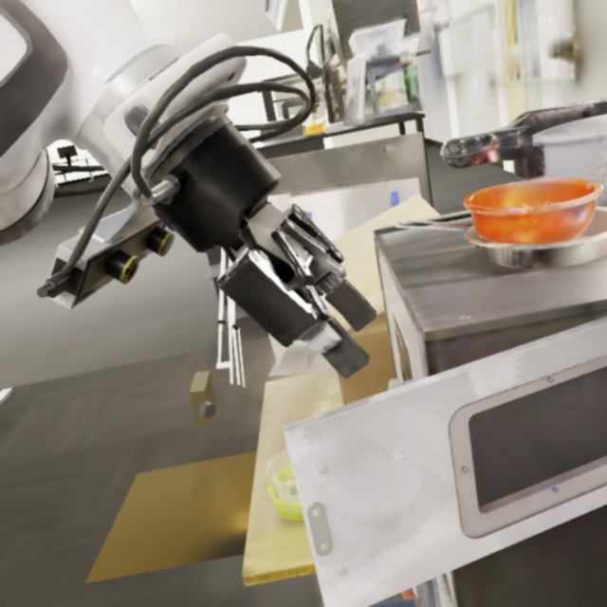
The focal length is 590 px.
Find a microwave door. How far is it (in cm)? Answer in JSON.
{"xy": [424, 465], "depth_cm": 38.8}
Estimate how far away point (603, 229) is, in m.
0.526
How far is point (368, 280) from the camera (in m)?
1.131
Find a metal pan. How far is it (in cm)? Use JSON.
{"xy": [584, 244], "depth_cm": 46.7}
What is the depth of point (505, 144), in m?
0.591
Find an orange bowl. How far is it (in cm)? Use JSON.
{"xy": [553, 217], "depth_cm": 46.7}
